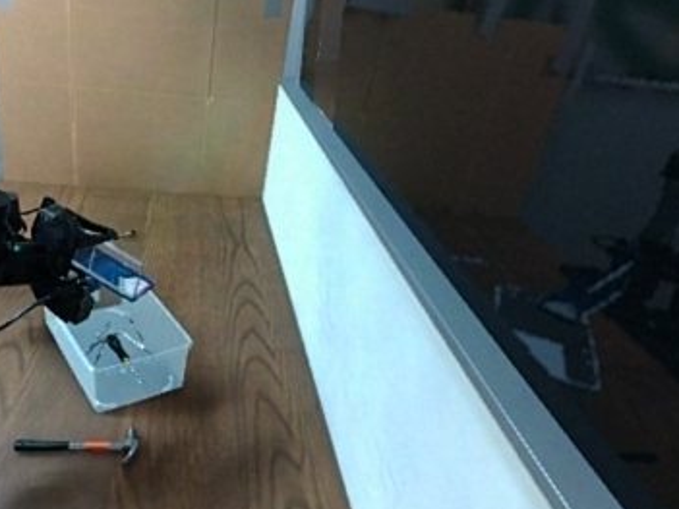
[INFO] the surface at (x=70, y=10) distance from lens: 146 cm
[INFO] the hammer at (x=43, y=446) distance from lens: 81 cm
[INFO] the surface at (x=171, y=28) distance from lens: 155 cm
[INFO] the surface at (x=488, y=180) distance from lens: 65 cm
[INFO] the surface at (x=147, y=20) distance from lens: 152 cm
